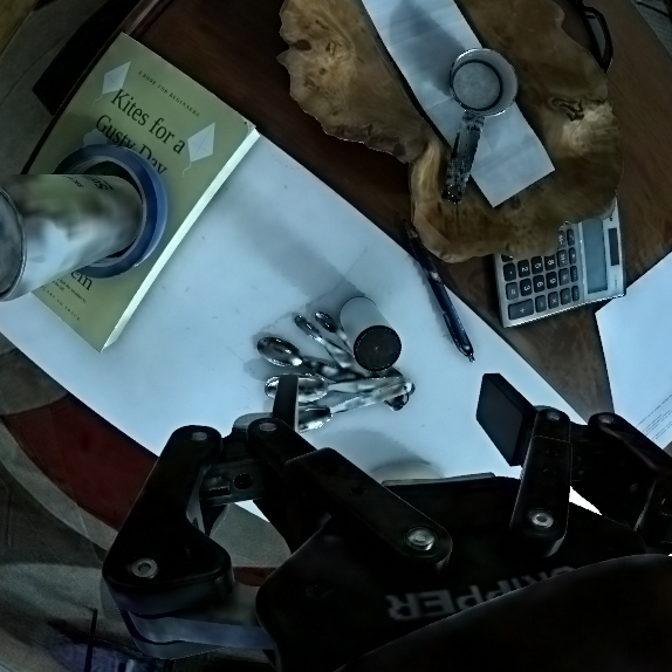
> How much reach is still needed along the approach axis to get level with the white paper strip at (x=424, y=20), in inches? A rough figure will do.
Close to 7 inches.
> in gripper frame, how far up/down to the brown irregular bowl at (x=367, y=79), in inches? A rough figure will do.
The gripper should go 7 inches up.
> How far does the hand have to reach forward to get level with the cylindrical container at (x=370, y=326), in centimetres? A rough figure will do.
I'd say 10 centimetres.
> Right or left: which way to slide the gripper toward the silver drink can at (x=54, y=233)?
Confirmed: left.
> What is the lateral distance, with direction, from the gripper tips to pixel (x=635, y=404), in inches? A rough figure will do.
Something like 14 inches to the right.
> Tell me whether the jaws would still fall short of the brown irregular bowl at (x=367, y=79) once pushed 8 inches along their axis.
No.
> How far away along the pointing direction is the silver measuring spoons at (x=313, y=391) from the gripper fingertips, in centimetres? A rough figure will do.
It's 17 centimetres.
